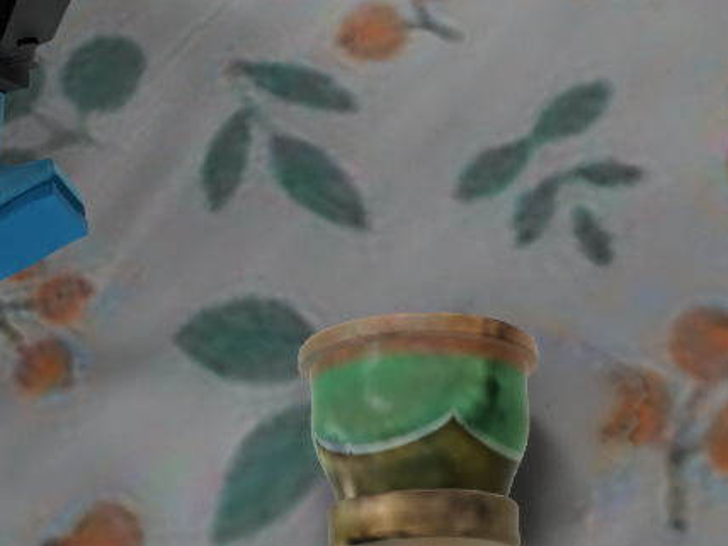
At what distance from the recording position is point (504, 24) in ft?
1.550

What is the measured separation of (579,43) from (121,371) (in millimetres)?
171

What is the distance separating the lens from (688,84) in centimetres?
44.5

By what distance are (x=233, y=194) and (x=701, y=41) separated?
150 millimetres

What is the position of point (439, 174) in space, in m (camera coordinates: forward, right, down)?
(0.452, 0.023, -0.030)

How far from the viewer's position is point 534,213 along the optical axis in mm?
437

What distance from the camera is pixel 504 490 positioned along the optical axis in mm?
368

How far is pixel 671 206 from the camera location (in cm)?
42.7

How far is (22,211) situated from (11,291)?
0.370ft

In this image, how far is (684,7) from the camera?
1.504ft

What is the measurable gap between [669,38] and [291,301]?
13.9cm

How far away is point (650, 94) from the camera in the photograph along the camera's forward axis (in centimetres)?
44.7

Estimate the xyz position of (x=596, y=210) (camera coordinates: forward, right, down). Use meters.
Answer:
(0.433, 0.067, -0.018)

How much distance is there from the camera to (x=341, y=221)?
0.452 metres

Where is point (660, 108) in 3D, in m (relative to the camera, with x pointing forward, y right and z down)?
(0.444, 0.088, -0.049)

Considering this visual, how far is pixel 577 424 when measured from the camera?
1.321ft
